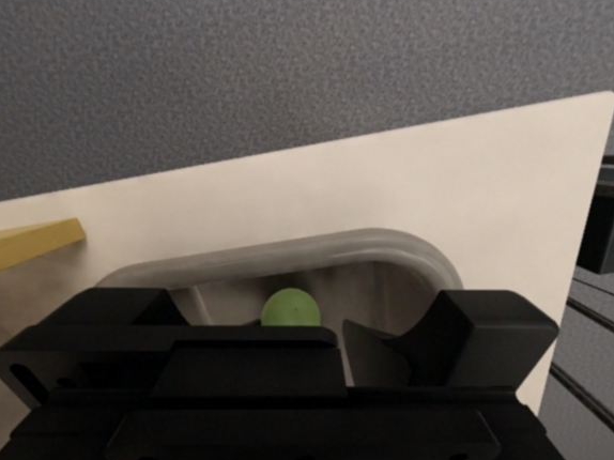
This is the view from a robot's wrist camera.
- Which object, pixel (152, 341) or pixel (267, 115), has more distance to the camera? Answer in a sentence.
- That's pixel (267, 115).
- Say the depth of pixel (40, 72). [mm] Tell me briefly.
- 607 millimeters from the camera.
- Please report the distance between the lens and pixel (600, 226). [mm] Tell me briefly.
- 408 millimeters or so.
- How far from the camera would you say pixel (602, 107) is? [mm] Tell me briefly.
- Around 72 millimeters.
- More than 100 millimeters between the camera and pixel (347, 302)?
- yes
